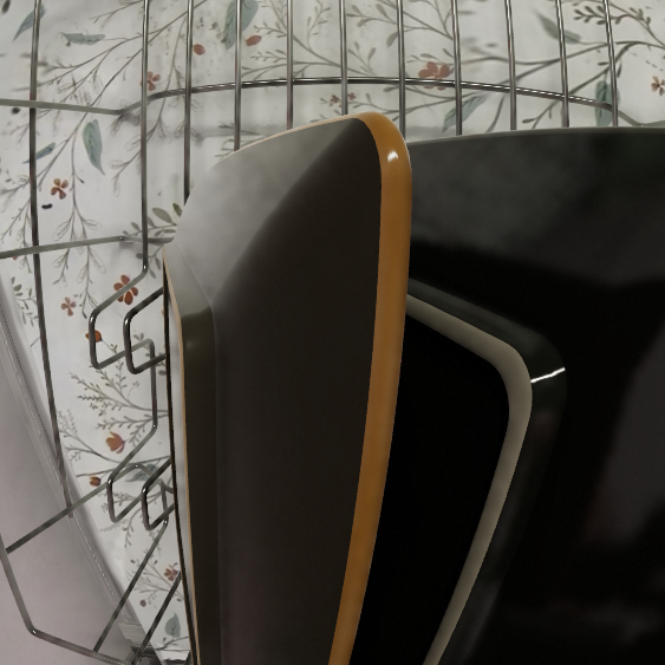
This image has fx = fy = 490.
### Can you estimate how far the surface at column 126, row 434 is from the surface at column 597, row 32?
Roughly 36.8 centimeters.

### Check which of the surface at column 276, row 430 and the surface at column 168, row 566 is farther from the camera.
The surface at column 168, row 566 is the farther one.

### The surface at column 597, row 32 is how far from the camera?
About 20.4 centimeters from the camera.

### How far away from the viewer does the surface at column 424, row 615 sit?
Its depth is about 9.2 centimeters.

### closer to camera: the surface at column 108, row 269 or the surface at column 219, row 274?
The surface at column 219, row 274 is closer.

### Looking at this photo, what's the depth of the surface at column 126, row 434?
Looks like 29.7 centimeters.

